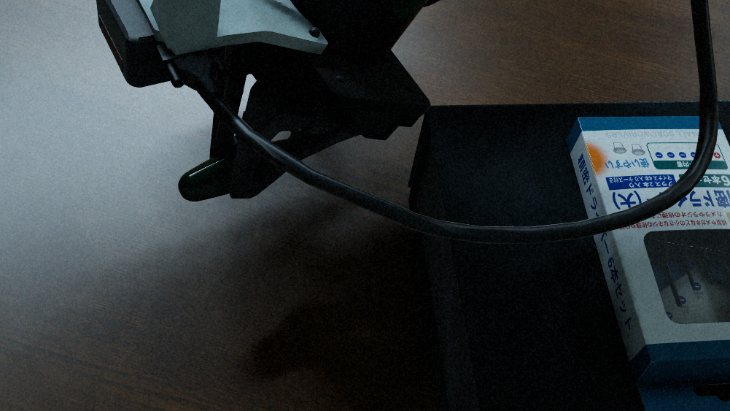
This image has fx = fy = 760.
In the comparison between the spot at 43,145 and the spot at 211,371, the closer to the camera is the spot at 211,371.
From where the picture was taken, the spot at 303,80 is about 0.320 m away.
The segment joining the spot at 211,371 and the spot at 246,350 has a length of 0.022 m.
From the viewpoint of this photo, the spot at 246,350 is 0.417 m away.
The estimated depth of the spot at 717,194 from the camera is 0.369 m.
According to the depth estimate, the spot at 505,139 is 0.404 m from the camera.
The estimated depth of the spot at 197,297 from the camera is 0.432 m.
